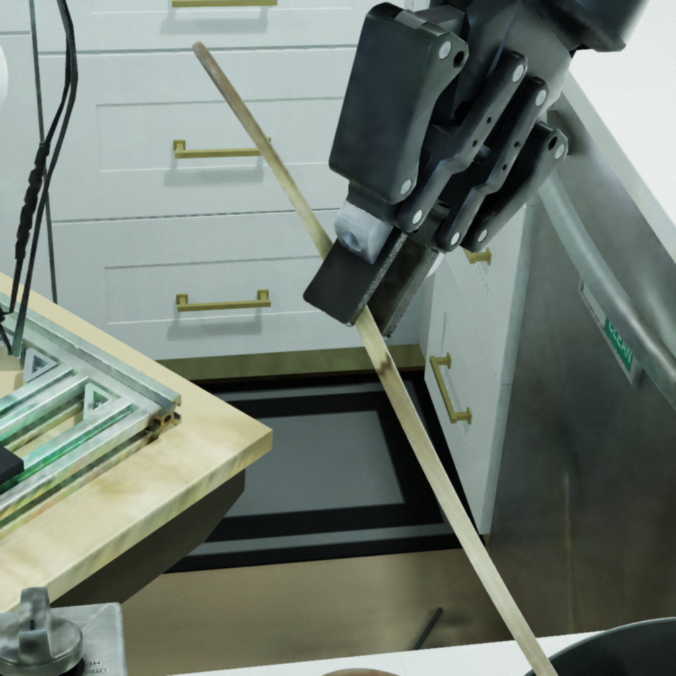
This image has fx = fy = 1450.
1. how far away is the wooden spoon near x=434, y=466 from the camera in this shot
0.47 metres
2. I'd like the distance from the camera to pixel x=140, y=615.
2.10 metres
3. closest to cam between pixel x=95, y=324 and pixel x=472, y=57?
pixel x=472, y=57
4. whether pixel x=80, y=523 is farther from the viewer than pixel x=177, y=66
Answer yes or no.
no
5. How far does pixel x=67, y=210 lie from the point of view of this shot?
2.20 metres
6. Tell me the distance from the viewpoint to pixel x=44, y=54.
2.05 metres
